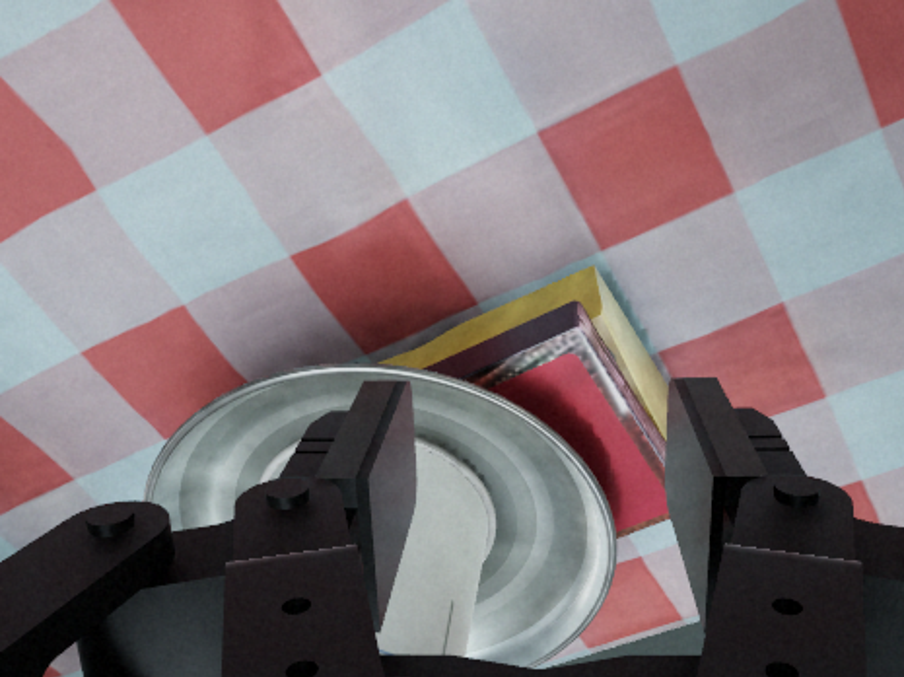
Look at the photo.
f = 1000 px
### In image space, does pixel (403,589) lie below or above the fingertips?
Below.

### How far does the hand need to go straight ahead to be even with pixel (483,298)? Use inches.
5.8 in.

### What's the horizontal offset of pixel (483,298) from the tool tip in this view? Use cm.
Left: 1.6 cm.

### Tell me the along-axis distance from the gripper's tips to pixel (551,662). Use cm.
19.6 cm.

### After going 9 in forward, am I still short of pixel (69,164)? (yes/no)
No.

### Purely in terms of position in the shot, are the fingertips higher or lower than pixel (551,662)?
Higher.

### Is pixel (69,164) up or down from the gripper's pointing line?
Up.

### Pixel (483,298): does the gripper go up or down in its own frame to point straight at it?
Down.

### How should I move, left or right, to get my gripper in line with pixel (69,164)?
Left.

